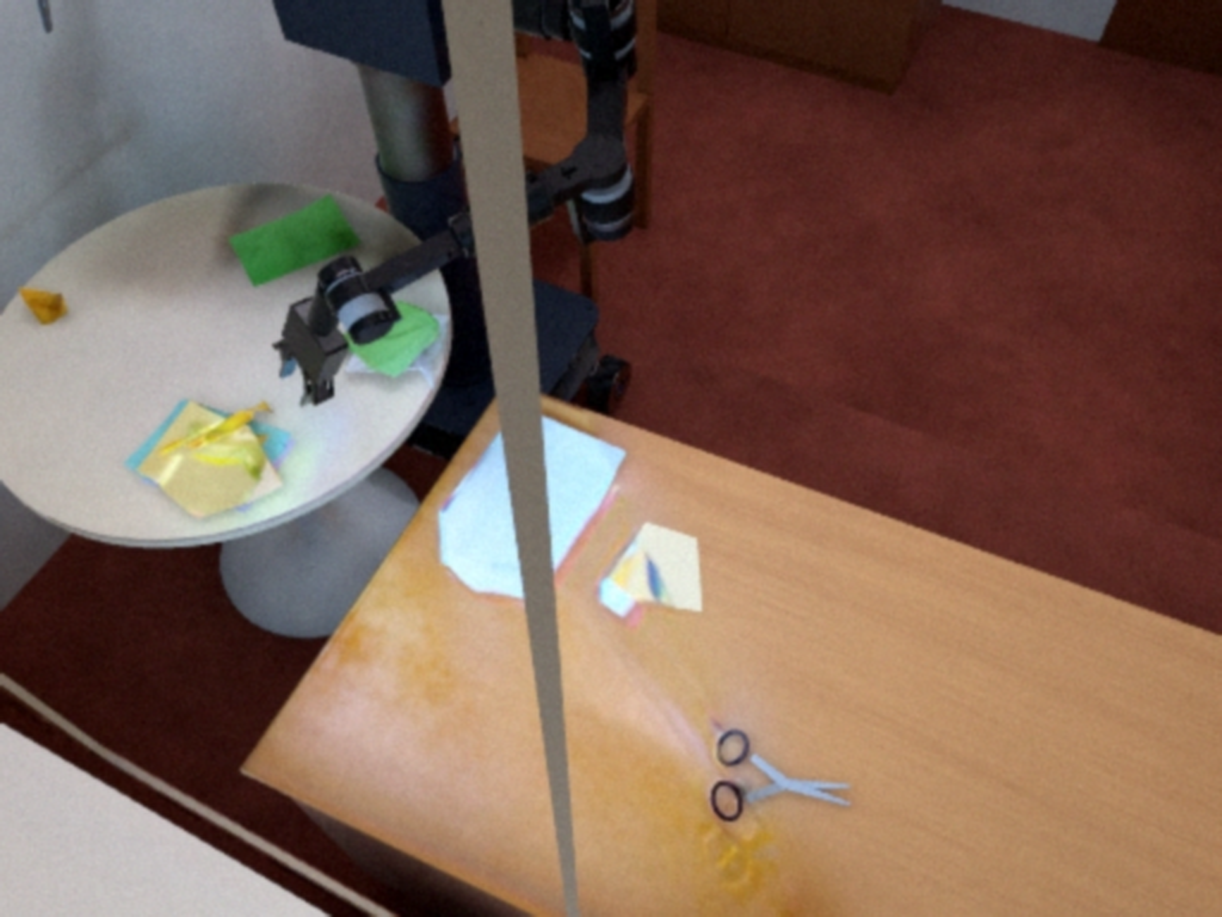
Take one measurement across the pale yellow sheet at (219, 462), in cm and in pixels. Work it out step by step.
Real span ≈ 16.2 cm
Opposite edges: (184, 508), (248, 427)
Span in pixels = √((248 - 184)² + (508 - 427)²) = 103 px
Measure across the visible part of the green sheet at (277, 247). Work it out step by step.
Real span ≈ 21.2 cm
Opposite edges: (241, 264), (345, 218)
Span in pixels = √((345 - 241)² + (264 - 218)²) = 114 px
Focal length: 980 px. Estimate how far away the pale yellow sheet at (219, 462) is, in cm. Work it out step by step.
Depth = focal length × real span / span in pixels = 980 × 16.2 / 103 = 154.1 cm
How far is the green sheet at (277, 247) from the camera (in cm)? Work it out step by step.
Depth = focal length × real span / span in pixels = 980 × 21.2 / 114 = 182.2 cm
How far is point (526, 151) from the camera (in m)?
2.42
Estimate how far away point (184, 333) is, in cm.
172.2
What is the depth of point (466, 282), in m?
2.02
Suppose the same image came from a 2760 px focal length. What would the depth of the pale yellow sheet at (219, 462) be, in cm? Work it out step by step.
Depth = focal length × real span / span in pixels = 2760 × 16.2 / 103 = 434.1 cm
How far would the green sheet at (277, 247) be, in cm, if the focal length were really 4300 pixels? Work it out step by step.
Depth = focal length × real span / span in pixels = 4300 × 21.2 / 114 = 799.6 cm
